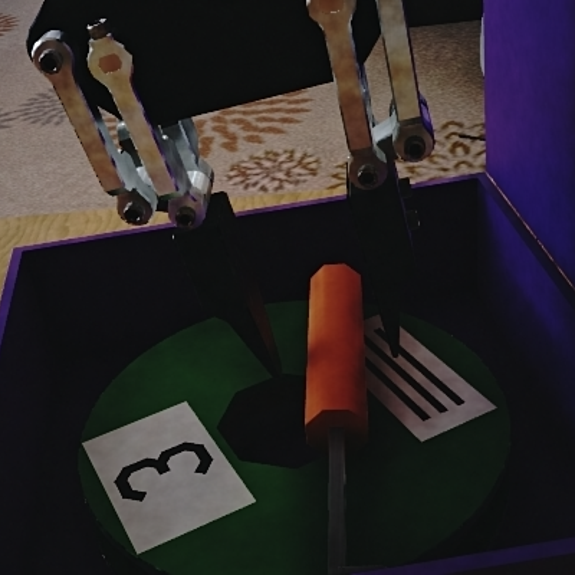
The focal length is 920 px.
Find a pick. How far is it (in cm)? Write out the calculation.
Location: (331, 345)
Endpoints: (304, 422), (367, 417)
Size in pixels = √((367 - 304)² + (422 - 417)²) = 63 px
Actual size ≈ 1.7 cm
Distance = focal length × actual size / size in pixels = 920 × 1.7 / 63 = 24.8 cm
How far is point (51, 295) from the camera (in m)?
0.337
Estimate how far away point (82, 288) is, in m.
0.337
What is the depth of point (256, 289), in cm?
27.0
